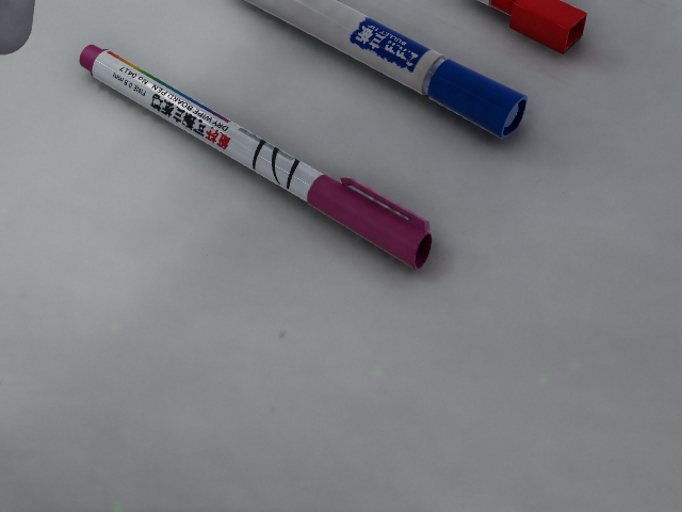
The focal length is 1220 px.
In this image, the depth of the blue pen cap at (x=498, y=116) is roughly 40.3cm.
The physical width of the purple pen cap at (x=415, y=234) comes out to 1.5cm.
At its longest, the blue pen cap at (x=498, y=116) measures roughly 3.4cm.
